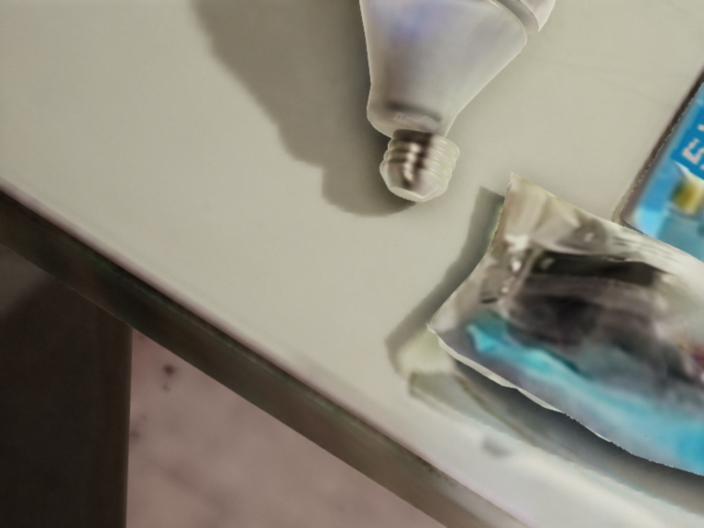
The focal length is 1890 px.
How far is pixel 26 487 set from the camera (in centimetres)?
115.5

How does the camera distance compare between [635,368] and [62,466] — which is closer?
[635,368]

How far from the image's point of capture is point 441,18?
0.672m

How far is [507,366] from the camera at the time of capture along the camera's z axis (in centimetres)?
65.9

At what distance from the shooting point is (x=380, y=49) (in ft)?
2.246

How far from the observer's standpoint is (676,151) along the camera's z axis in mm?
735

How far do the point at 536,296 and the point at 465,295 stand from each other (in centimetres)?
2.5

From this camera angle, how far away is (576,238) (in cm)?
68.9

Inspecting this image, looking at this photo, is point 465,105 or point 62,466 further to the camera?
point 62,466

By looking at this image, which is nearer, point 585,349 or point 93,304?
point 585,349

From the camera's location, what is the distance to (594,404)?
662 millimetres

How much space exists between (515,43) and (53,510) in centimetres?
57.3

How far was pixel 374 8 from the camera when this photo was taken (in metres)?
0.687

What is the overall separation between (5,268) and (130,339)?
0.312 ft

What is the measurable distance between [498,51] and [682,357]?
128mm

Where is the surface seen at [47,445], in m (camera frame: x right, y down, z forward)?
(-0.189, 0.112, 1.170)

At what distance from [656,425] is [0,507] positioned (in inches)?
23.08

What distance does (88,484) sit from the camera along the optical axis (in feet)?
3.831

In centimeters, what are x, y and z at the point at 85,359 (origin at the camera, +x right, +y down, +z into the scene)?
(-16.9, 6.1, 120.0)

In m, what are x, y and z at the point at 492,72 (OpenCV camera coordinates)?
(0.051, -0.070, 0.691)
